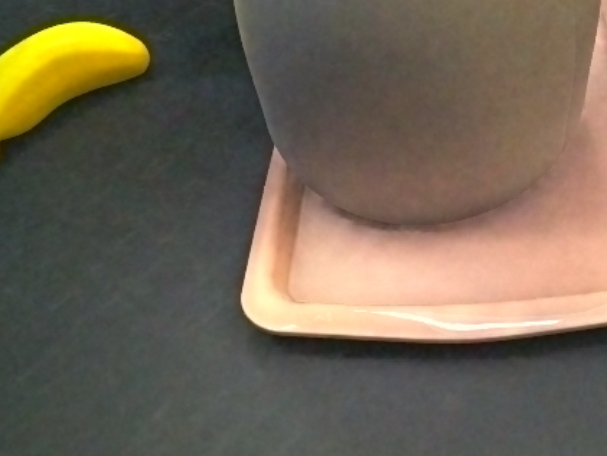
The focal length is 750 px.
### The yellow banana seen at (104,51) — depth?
38.0 centimeters

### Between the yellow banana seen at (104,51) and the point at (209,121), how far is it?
7.0 centimeters

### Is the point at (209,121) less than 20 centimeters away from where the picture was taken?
no

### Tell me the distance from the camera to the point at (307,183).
27.7 centimeters

